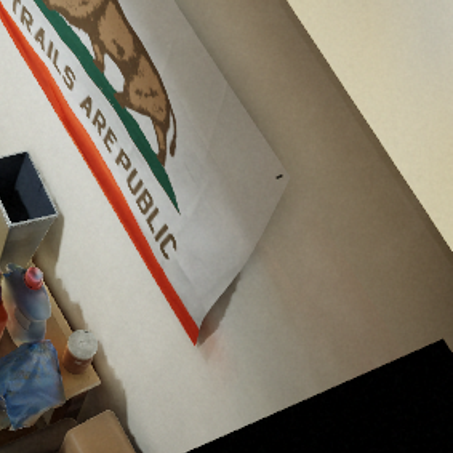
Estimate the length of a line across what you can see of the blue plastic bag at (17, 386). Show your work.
Physical size ≈ 20.0 cm
Opposite edges: (0, 358), (37, 419)
Size in pixels = √((37 - 0)² + (419 - 358)²) = 71 px
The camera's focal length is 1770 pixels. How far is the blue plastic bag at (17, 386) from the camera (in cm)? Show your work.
Distance = focal length · physical size / size in pixels = 1770 · 20.0 / 71 = 498.6 cm
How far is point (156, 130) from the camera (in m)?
4.19
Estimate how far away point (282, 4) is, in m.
3.47
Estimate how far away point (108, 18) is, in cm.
418.8
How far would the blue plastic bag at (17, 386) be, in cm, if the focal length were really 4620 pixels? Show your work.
Distance = focal length · physical size / size in pixels = 4620 · 20.0 / 71 = 1301.4 cm
